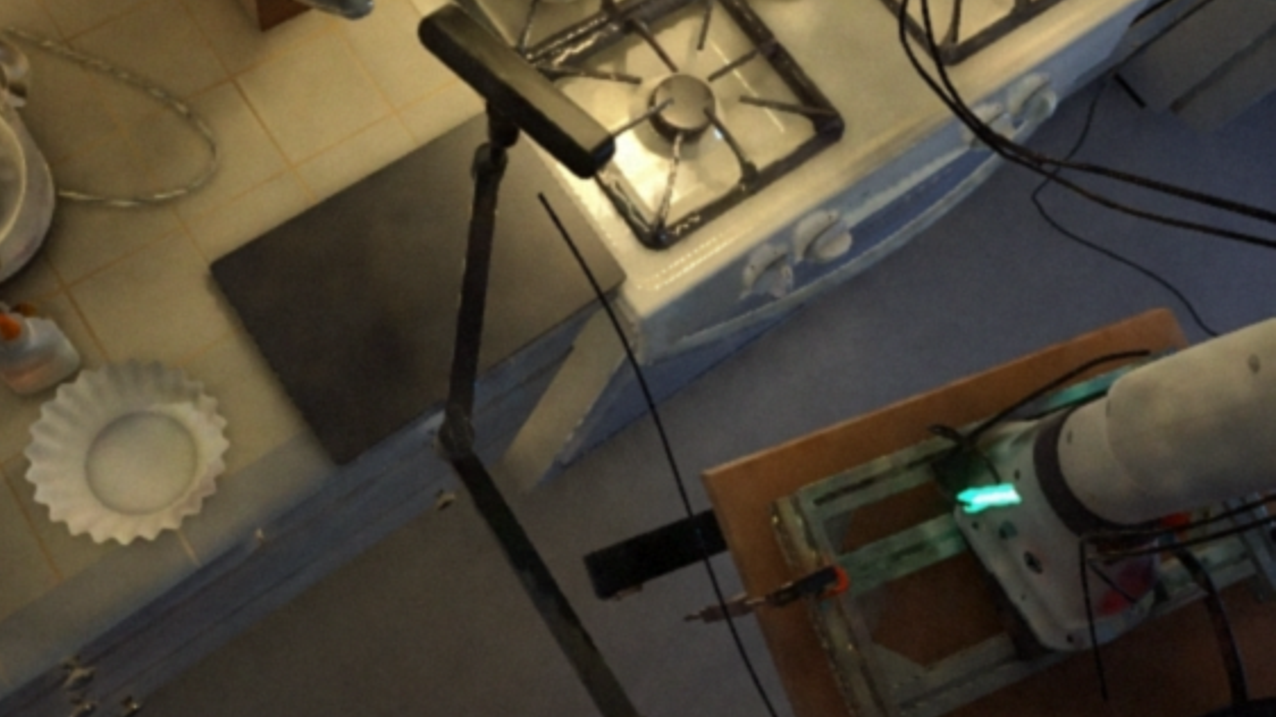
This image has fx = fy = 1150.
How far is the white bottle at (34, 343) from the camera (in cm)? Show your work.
True size: about 5.8 cm
Edge pixels: (2, 376), (54, 324)
Apparent size = sqrt((54 - 2)^2 + (376 - 324)^2) = 74 px
Distance = focal length * true size / apparent size = 1150 * 5.8 / 74 = 90.1 cm
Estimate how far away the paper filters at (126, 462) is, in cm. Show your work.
True size: about 13.5 cm
Edge pixels: (117, 365), (134, 537)
Apparent size = sqrt((134 - 117)^2 + (537 - 365)^2) = 173 px
Distance = focal length * true size / apparent size = 1150 * 13.5 / 173 = 89.7 cm
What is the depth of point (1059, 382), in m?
1.24
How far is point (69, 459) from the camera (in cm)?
92.0
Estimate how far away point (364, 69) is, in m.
1.12
